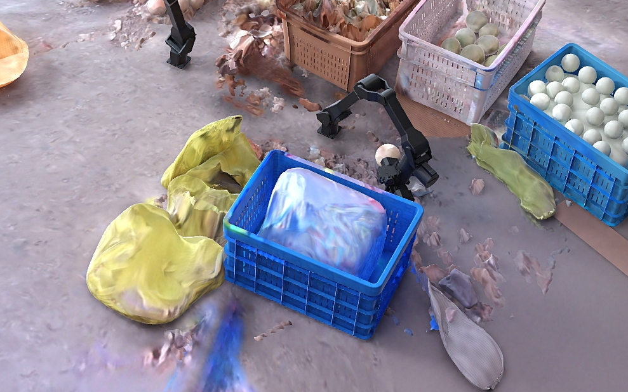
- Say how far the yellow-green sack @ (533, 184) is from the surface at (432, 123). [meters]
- ~0.45 m.
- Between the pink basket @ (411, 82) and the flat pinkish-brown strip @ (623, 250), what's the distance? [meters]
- ~0.98 m.
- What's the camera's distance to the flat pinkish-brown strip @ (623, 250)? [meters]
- ~4.79 m.
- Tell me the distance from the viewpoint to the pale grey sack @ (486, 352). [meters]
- ~4.44 m.
